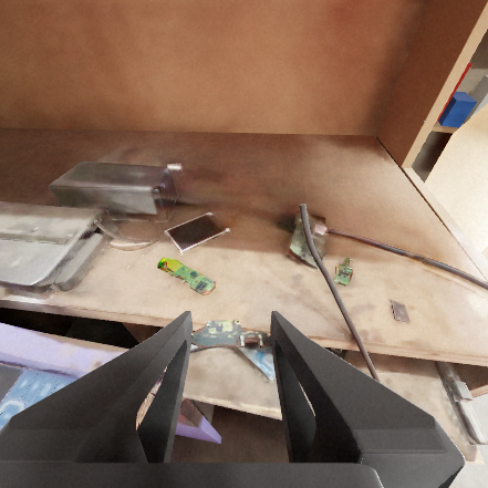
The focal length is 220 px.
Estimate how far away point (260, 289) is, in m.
0.198
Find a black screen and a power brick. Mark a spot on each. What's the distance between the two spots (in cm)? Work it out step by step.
Black screen: pixel (203, 231), depth ≈ 24.7 cm
Power brick: pixel (132, 197), depth ≈ 24.5 cm
Difference across the image ≈ 8.6 cm
Depth difference = 24.7 − 24.5 = 0.2 cm
Distance = √(difference across the image² + depth difference²) = √(8.6² + 0.2²) = 8.6 cm
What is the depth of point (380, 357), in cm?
23.5
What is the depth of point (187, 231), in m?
0.248
